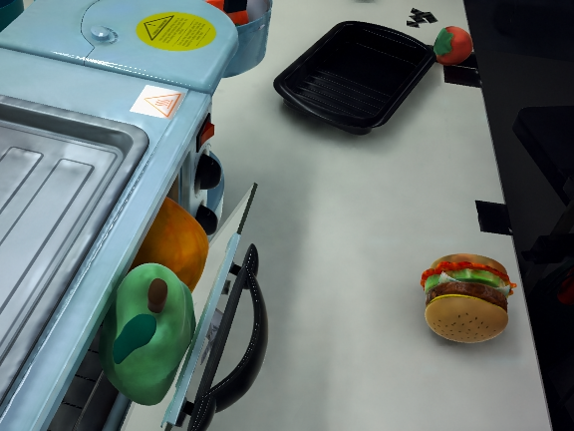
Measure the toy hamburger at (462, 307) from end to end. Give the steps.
Real size ≈ 7.9 cm
Edges: (454, 341), (475, 254)
Apparent size = √((475 - 454)² + (341 - 254)²) = 89 px
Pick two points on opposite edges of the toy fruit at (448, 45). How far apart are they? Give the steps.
Real size ≈ 5.4 cm
Edges: (433, 45), (473, 45)
Apparent size = 473 - 433 = 40 px
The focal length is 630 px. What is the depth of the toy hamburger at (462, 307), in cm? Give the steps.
Distance = focal length × real size / apparent size = 630 × 7.9 / 89 = 55.9 cm
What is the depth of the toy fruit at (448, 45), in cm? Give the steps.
Distance = focal length × real size / apparent size = 630 × 5.4 / 40 = 85.0 cm
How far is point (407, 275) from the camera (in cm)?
62.5
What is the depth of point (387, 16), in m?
1.011
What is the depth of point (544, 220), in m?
1.829
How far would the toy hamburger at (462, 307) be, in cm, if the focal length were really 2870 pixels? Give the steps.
Distance = focal length × real size / apparent size = 2870 × 7.9 / 89 = 254.8 cm
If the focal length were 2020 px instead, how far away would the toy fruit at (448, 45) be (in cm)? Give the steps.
Distance = focal length × real size / apparent size = 2020 × 5.4 / 40 = 272.7 cm
